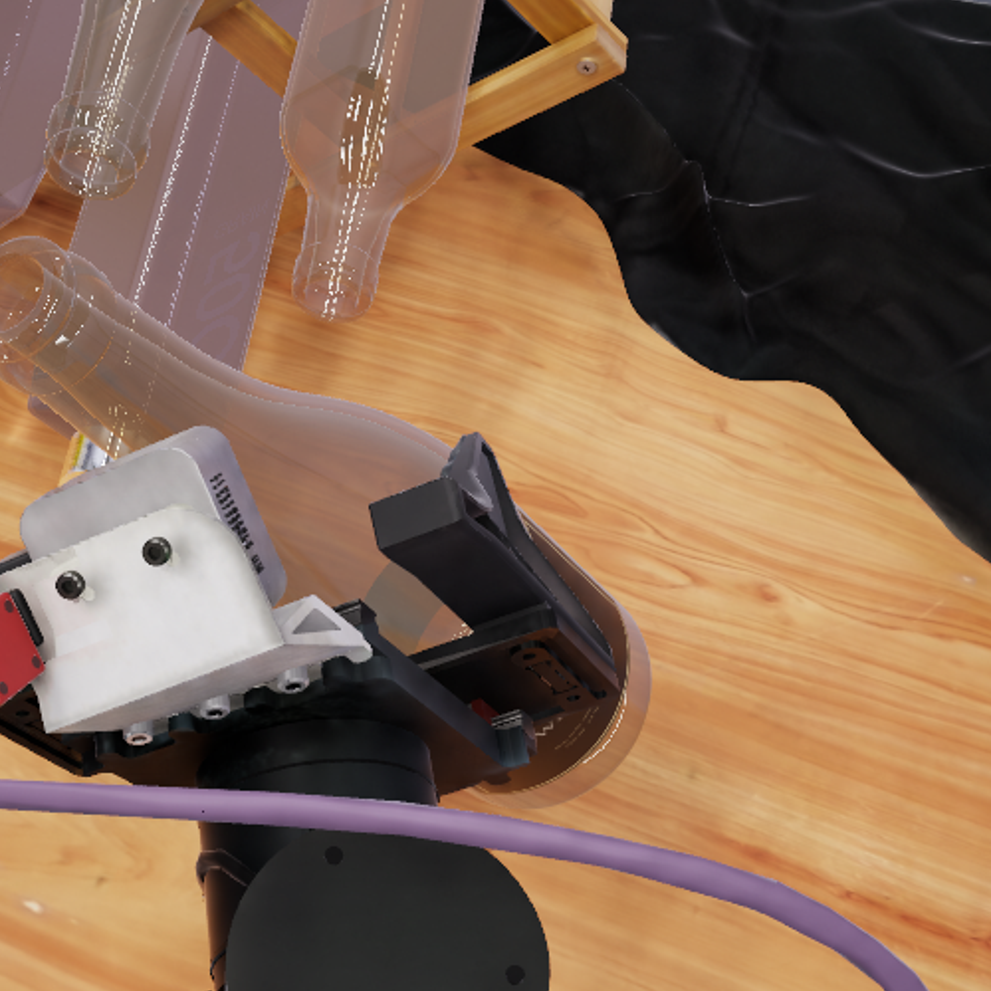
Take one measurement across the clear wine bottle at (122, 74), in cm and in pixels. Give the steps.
Real span ≈ 3.1 cm
Opposite edges: (71, 53), (164, 91)
Span in the image = √((164 - 71)² + (91 - 53)²) = 100 px
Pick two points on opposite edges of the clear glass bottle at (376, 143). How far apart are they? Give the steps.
Real span ≈ 6.5 cm
Opposite edges: (279, 125), (451, 157)
Span in the image = √((451 - 279)² + (157 - 125)²) = 175 px
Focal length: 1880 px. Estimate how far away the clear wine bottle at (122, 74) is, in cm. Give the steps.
Distance from the camera = focal length · real span / span in the image = 1880 · 3.1 / 100 = 58.3 cm
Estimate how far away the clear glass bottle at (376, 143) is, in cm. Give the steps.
Distance from the camera = focal length · real span / span in the image = 1880 · 6.5 / 175 = 69.8 cm
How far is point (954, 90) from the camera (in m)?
0.880
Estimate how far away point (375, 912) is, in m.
0.333
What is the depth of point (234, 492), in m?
0.382
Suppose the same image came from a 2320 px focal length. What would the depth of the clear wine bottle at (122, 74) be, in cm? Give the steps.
Distance from the camera = focal length · real span / span in the image = 2320 · 3.1 / 100 = 71.9 cm
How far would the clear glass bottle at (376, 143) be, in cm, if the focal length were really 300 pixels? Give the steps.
Distance from the camera = focal length · real span / span in the image = 300 · 6.5 / 175 = 11.1 cm
